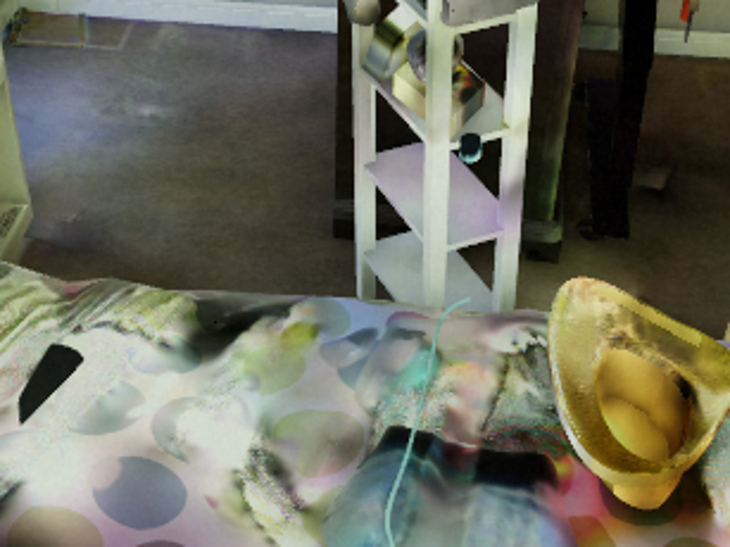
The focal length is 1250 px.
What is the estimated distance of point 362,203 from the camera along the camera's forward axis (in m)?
2.482

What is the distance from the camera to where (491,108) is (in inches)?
85.55

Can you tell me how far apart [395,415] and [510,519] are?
11.21 inches

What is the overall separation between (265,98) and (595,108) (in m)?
0.834

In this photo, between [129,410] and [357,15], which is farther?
[357,15]

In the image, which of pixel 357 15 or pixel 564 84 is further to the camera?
pixel 564 84

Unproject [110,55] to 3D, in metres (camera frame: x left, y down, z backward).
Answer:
(0.712, -0.611, -3.418)

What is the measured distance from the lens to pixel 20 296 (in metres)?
2.055

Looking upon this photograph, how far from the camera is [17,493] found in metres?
1.763

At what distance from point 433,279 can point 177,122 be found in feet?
3.797

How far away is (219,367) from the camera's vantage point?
196.7 cm

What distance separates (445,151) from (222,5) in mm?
1628

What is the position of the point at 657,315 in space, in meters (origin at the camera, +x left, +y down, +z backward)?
(-0.420, 0.058, -1.896)

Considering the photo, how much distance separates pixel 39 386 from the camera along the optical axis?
1847 millimetres

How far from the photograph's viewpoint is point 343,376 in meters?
1.958

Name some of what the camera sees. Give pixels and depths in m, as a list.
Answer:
- hat (659, 393): 1.872 m

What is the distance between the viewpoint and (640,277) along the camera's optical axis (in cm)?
276.3
